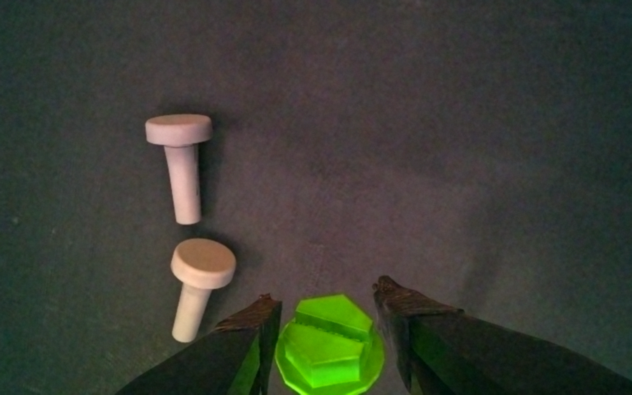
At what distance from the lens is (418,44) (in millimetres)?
231

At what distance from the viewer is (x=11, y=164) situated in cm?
28.1

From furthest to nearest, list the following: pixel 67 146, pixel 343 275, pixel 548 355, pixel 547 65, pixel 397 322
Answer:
1. pixel 67 146
2. pixel 343 275
3. pixel 547 65
4. pixel 397 322
5. pixel 548 355

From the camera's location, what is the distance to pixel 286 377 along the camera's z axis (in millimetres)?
139

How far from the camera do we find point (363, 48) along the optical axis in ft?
0.774

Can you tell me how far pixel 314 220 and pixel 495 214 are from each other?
92 millimetres

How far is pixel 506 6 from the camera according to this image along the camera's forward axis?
222 mm

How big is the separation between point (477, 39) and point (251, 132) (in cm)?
12.2

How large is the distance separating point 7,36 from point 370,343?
27.0 cm

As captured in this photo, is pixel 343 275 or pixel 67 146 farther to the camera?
pixel 67 146

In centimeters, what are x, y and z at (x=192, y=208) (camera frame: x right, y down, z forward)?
(-6.5, 0.6, 24.9)

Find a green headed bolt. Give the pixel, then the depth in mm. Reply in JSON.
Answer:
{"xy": [336, 330], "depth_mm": 143}

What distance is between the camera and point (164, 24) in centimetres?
25.3

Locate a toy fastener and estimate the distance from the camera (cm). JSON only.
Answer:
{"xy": [161, 131], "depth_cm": 22.5}

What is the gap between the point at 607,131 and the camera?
0.221 meters

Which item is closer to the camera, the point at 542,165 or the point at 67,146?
the point at 542,165

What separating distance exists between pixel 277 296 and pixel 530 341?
18.3 centimetres

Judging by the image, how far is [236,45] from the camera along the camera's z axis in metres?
0.247

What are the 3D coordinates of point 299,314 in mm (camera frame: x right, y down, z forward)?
(-5, 36, 146)
